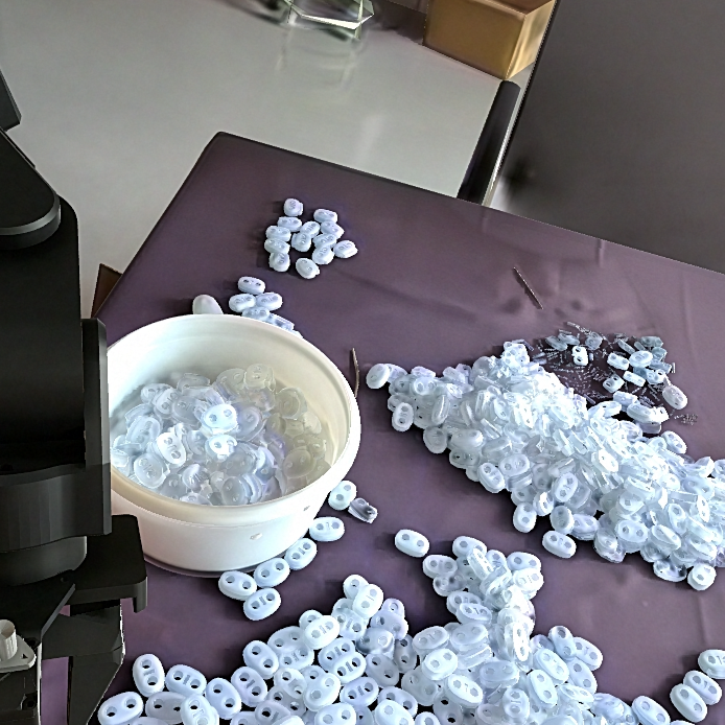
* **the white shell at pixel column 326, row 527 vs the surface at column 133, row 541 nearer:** The surface at column 133, row 541.
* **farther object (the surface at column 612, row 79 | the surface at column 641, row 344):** The surface at column 612, row 79.
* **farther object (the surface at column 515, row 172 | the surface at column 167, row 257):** The surface at column 515, row 172.
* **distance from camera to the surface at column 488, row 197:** 1296 millimetres.
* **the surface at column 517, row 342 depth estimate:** 733 millimetres.
